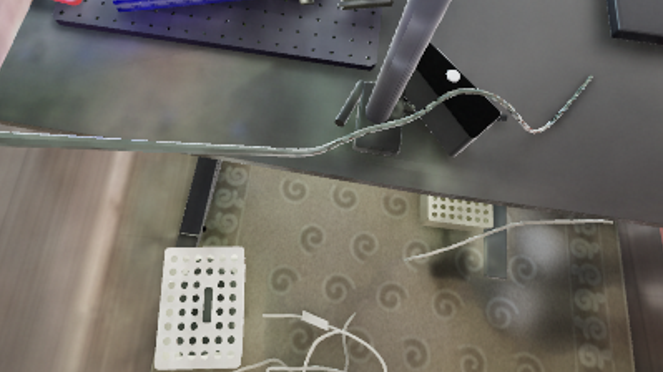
- How far does the white crate at (198, 331) lie from the point of view of this shot? (in cm) No need to be exact. Number only.
= 112
- Judging by the image, how wide do you think the white crate at (198, 331) is? (in cm) No need to be exact. Number only.
= 23
